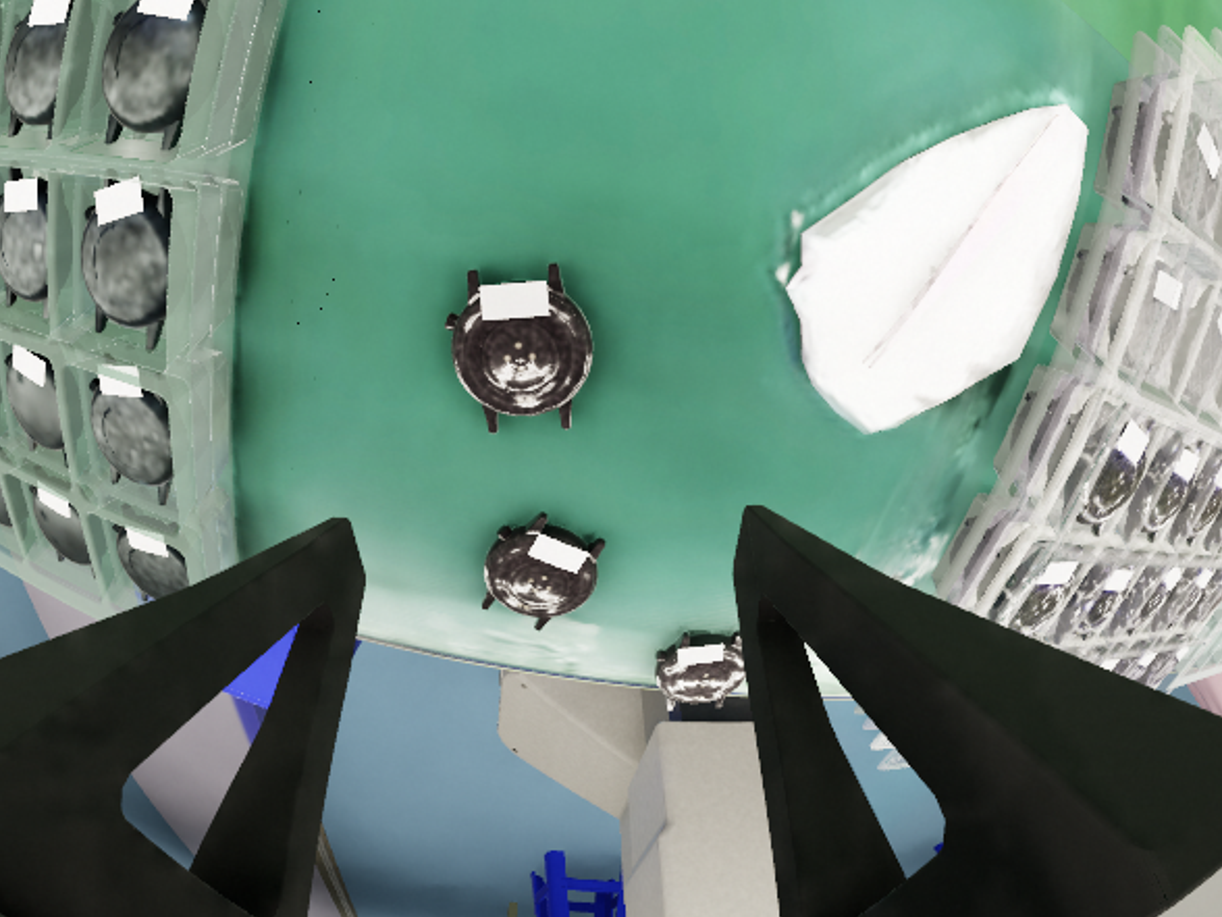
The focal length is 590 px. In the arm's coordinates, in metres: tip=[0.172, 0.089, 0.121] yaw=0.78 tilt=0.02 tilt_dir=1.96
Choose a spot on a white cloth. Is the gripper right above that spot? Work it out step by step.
White cloth: pixel (871, 269)
Spot straight below the gripper: (560, 343)
Offset right in the picture ≈ 0.100 m
Offset up in the picture ≈ 0.026 m
Picture right, in the arm's axes = (cos(yaw), sin(yaw)) = (cos(0.78), sin(0.78)) = (0.711, 0.703)
Picture up, in the arm's axes = (-sin(yaw), cos(yaw)) = (-0.703, 0.711)
Move = offset right × picture right + offset up × picture up = 0.100 × (0.711, 0.703) + 0.026 × (-0.703, 0.711) = (0.053, 0.089) m
New position = tip + move = (0.172, 0.089) + (0.053, 0.089) = (0.225, 0.178) m
Length of the move = √(0.053² + 0.089²) = 0.104 m
Lined up (within 0.02 m)? 0.104 ≥ 0.02, so no
